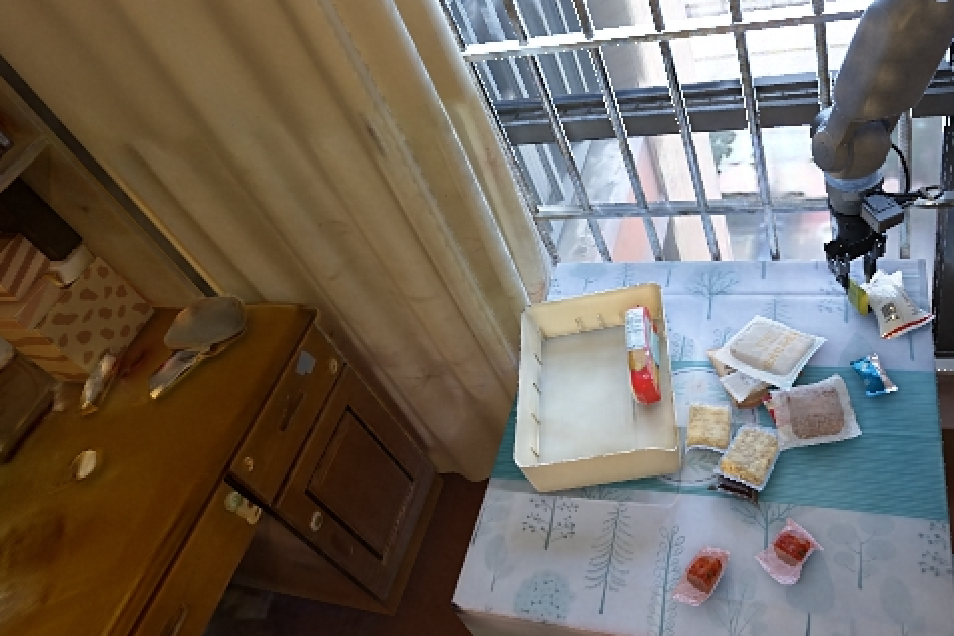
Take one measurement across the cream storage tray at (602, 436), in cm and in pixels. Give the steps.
True span: about 26.0 cm
Edge pixels: (517, 396), (673, 378)
Span in pixels = sqrt((673 - 517)^2 + (396 - 378)^2) = 157 px
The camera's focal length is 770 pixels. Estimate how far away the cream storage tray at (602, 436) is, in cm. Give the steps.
Depth = focal length * true span / span in pixels = 770 * 26.0 / 157 = 127.5 cm
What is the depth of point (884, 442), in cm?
111.5
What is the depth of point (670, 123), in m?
1.387
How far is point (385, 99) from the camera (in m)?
1.080
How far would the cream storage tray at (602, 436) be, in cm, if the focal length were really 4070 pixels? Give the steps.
Depth = focal length * true span / span in pixels = 4070 * 26.0 / 157 = 674.0 cm
